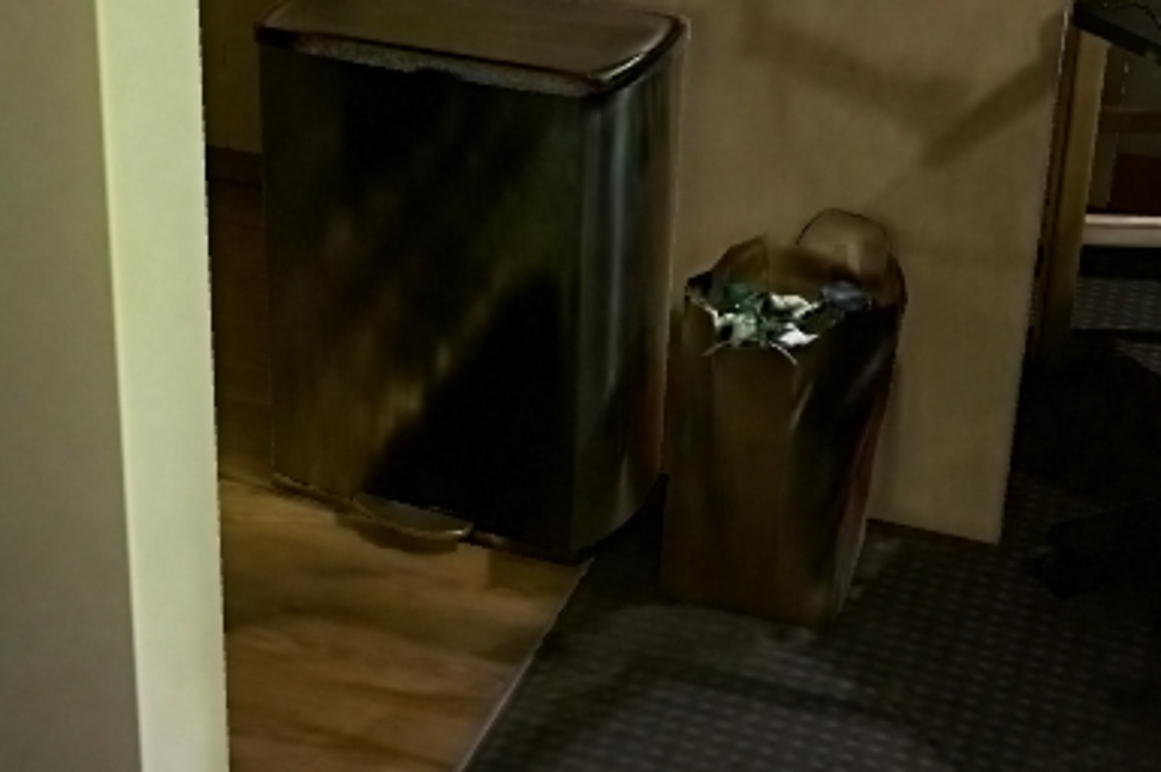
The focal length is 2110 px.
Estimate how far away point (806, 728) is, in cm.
233.5
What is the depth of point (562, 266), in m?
2.480
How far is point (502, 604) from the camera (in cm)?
255.7
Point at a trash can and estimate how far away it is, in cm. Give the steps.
Position in the image: (447, 287)
Endpoints: (265, 257), (672, 282)
Span in pixels = √((672 − 265)² + (282 − 257)²) = 408 px
Physical span ≈ 51.1 cm
Distance = focal length × physical span / span in pixels = 2110 × 51.1 / 408 = 264.3 cm
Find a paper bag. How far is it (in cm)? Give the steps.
Position in the image: (758, 468)
Endpoints: (675, 392), (880, 429)
Span in pixels = √((880 − 675)² + (429 − 392)²) = 208 px
Physical span ≈ 24.8 cm
Distance = focal length × physical span / span in pixels = 2110 × 24.8 / 208 = 251.6 cm
